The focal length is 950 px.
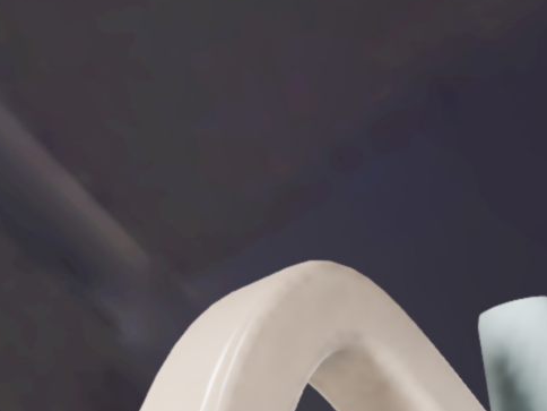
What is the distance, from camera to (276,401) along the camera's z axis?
10.6cm

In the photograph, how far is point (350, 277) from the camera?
13.0cm

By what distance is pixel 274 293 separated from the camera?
11.5 centimetres

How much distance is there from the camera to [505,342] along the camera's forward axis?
0.593 feet

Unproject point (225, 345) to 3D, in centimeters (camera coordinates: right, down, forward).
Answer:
(-0.5, 1.6, 10.6)

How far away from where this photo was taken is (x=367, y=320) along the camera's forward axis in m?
0.13

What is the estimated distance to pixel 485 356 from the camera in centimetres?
18.5

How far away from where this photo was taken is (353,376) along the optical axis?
0.13 m

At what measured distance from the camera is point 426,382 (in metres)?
0.14

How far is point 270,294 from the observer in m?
0.11
